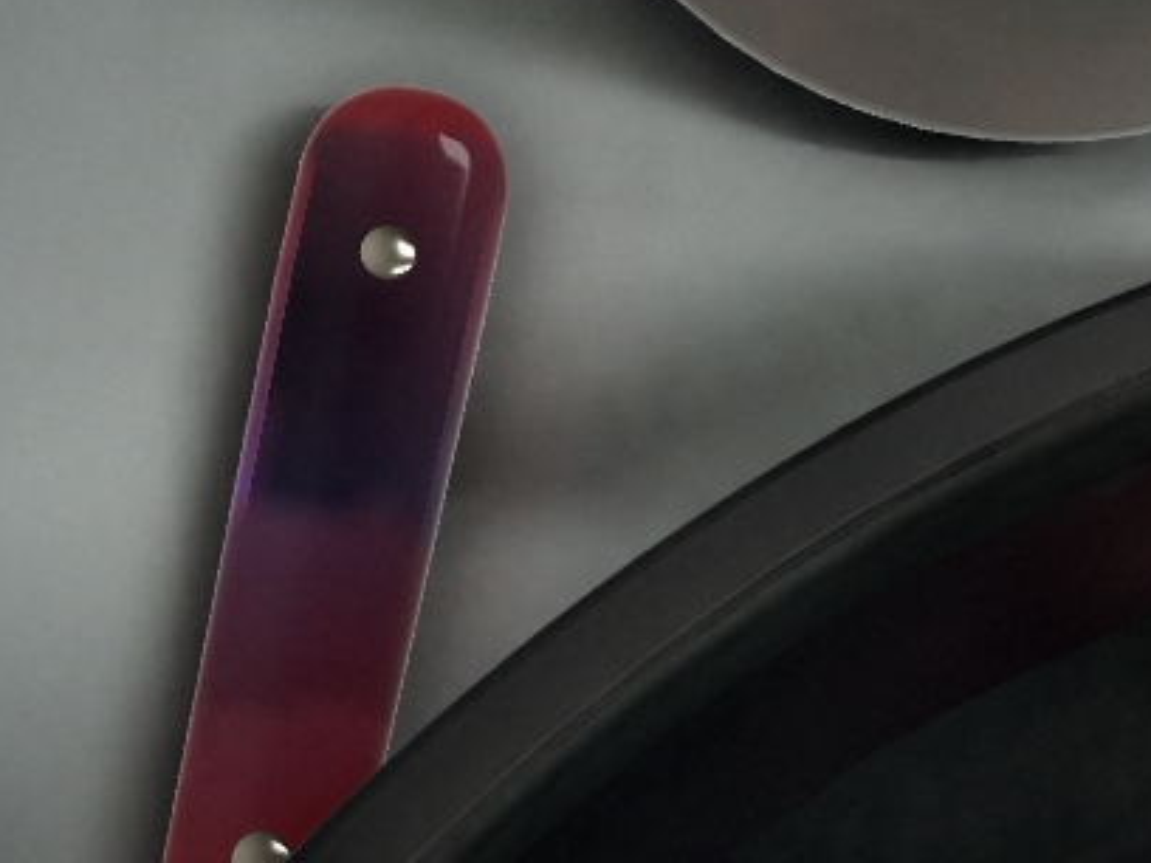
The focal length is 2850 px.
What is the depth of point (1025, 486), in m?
0.196
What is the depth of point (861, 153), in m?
0.254
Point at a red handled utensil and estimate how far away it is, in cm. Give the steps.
Location: (362, 503)
Edges: (239, 464), (442, 504)
Apparent size = sqrt((442 - 239)^2 + (504 - 464)^2) = 207 px
Physical size ≈ 1.6 cm
Distance = focal length * physical size / apparent size = 2850 * 1.6 / 207 = 22.0 cm
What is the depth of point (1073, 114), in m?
0.237
